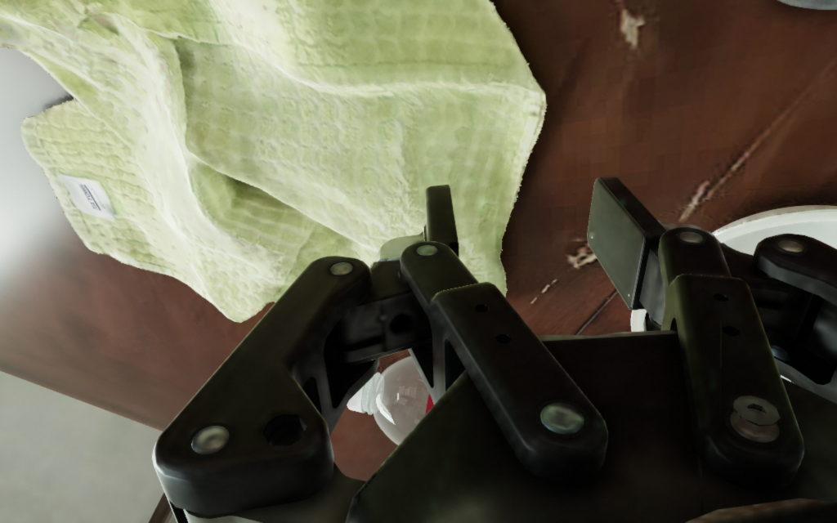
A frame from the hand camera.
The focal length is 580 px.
Q1. Where do I need to move, side to side and up and down, to be pointing at pixel x=146, y=70 in inches?
A1. Left by 5.9 inches, then up by 0.6 inches

Q2. Robot self-check: advance 6 inches in gripper direction; still short of pixel x=204, y=137?
A2. Nope

Q3. Find: distance between gripper tips and pixel x=239, y=59. Report lengths in inches.
A3. 5.8 inches

Q4. How big is the sideways gap from the hand to pixel x=204, y=137, and which way in inches?
A4. Left by 4.8 inches

Q5. From the fingertips, how far forward (along the gripper axis) is pixel x=146, y=70 in inches?
A5. 4.8 inches

